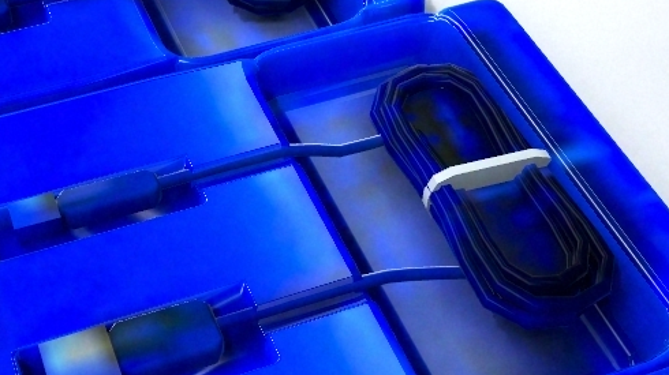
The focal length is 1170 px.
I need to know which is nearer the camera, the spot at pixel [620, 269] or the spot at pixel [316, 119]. The spot at pixel [620, 269].
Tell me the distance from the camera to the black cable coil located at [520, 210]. 9.2 in.
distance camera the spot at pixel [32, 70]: 9.7 in.
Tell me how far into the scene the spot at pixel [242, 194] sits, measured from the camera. 8.9 in.
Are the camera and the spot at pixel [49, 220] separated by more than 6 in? Yes.
